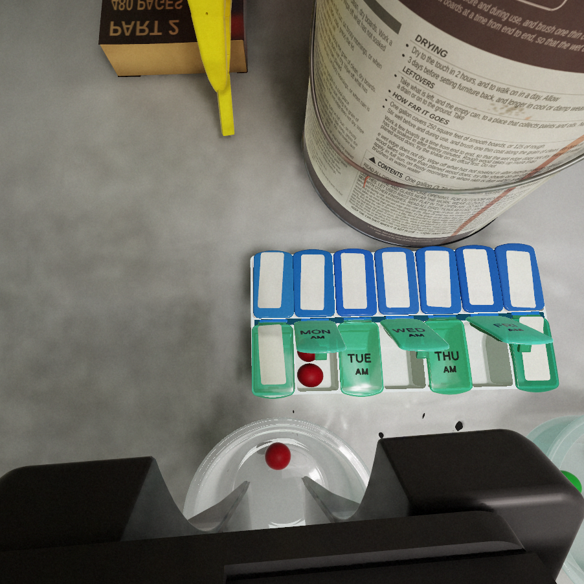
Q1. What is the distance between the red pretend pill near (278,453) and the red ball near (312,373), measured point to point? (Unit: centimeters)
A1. 5.2 cm

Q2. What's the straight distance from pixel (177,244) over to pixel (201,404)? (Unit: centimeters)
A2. 11.5 cm

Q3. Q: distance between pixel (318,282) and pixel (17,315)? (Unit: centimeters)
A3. 21.3 cm

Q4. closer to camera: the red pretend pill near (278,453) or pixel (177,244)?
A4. The red pretend pill near (278,453)

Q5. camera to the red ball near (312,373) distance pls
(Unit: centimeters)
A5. 22.4 cm

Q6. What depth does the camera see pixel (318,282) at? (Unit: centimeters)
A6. 22.3 cm

